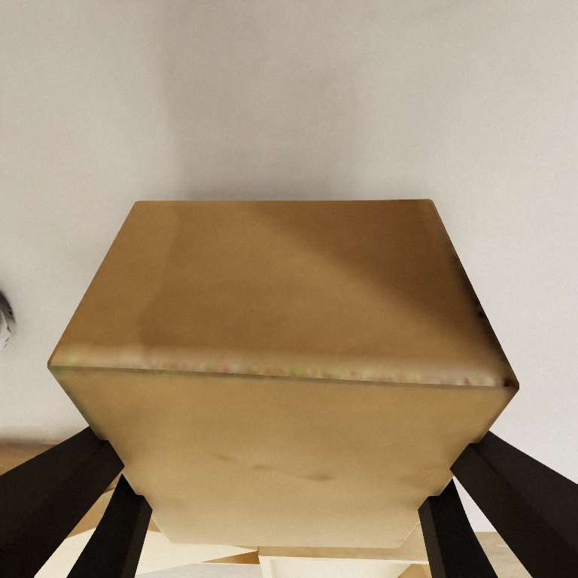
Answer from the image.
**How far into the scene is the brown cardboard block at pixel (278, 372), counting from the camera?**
about 0.061m

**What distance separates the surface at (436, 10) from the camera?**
about 0.082m

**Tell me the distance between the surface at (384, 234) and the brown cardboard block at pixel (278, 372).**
about 0.039m

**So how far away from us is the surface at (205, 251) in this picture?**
about 0.079m

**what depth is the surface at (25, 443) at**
about 0.232m

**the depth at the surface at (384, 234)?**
about 0.083m

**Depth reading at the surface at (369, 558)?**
about 0.245m

